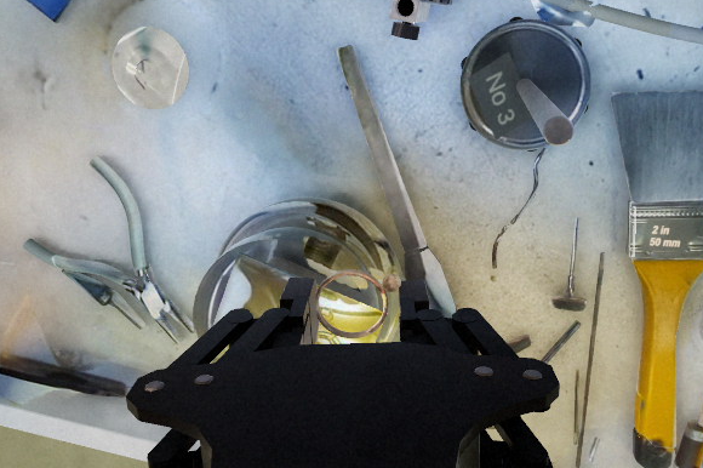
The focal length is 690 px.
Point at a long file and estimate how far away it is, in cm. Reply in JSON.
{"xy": [375, 137], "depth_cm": 41.1}
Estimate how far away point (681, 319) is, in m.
0.420
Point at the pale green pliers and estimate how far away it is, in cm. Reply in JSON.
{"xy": [150, 301], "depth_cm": 45.9}
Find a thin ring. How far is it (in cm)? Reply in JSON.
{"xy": [388, 280], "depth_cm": 20.3}
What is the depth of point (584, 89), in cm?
38.1
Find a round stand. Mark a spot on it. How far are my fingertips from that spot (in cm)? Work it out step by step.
Where the fingertips would meet: pixel (358, 300), depth ≈ 21.6 cm
Round stand: pixel (526, 62), depth ≈ 38.1 cm
Forward = object depth - fingertip depth = 38.1 - 21.6 = 16.5 cm
Right of the fingertips ≈ 8.7 cm
Down from the fingertips ≈ -11.4 cm
Distance = √(forward² + right² + down²) = √(16.5² + 8.7² + (-11.4)²) = 21.9 cm
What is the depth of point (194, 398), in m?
0.141
